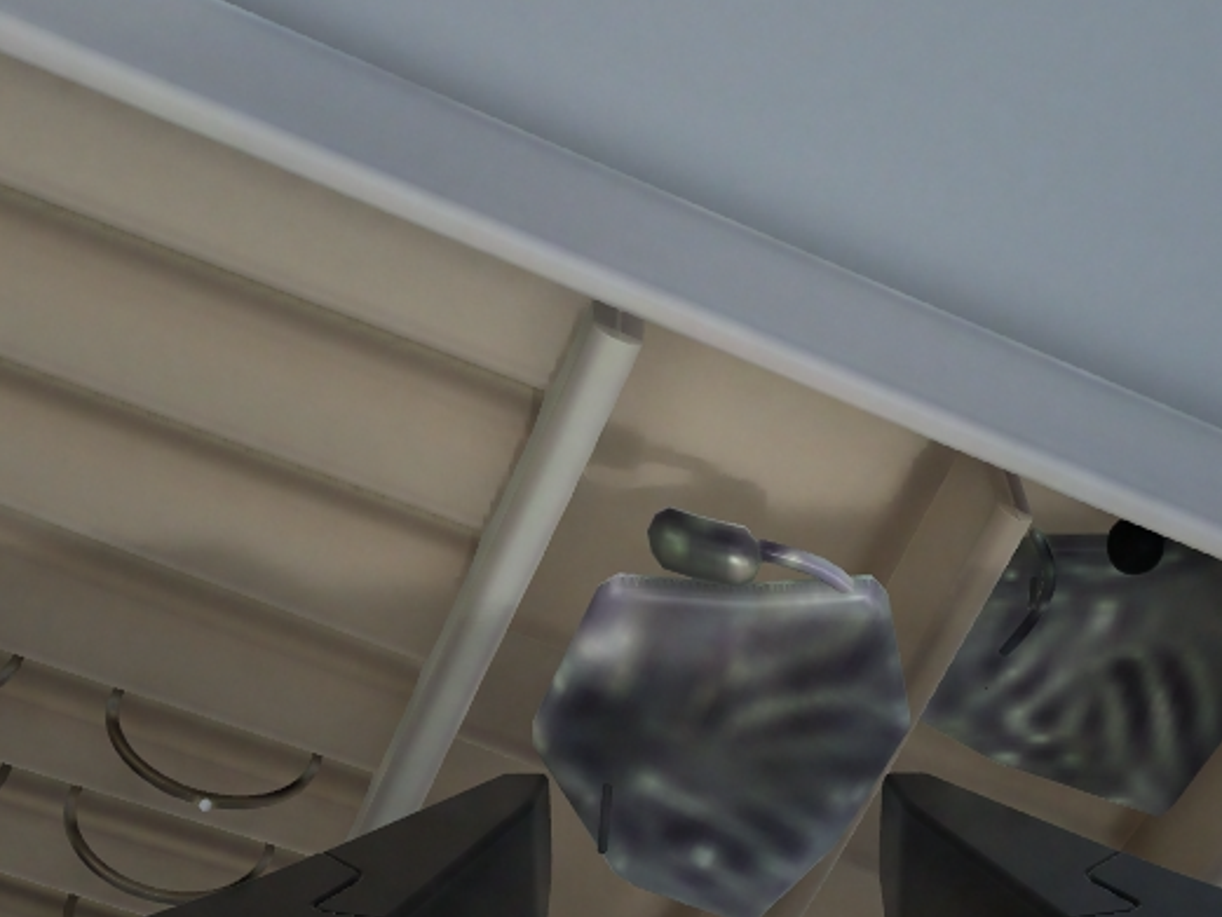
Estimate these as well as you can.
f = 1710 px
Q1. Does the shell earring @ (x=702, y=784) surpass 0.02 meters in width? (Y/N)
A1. Y.

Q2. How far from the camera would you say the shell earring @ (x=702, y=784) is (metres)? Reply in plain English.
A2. The camera sees the shell earring @ (x=702, y=784) at a depth of 0.152 meters.

